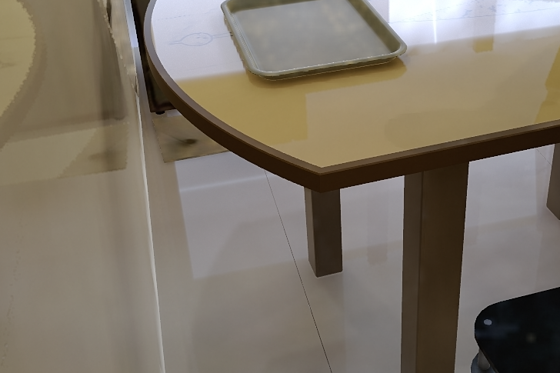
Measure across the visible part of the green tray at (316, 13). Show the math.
Physical size ≈ 22.9 cm
Edge pixels: (236, 41), (383, 18)
Size in pixels = √((383 - 236)² + (41 - 18)²) = 149 px
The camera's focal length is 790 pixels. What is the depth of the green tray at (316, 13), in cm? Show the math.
Depth = focal length × physical size / size in pixels = 790 × 22.9 / 149 = 121.4 cm
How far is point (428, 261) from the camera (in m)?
1.136
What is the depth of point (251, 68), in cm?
108.2
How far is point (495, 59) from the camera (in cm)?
111.8
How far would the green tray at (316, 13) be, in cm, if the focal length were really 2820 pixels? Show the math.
Depth = focal length × physical size / size in pixels = 2820 × 22.9 / 149 = 433.4 cm
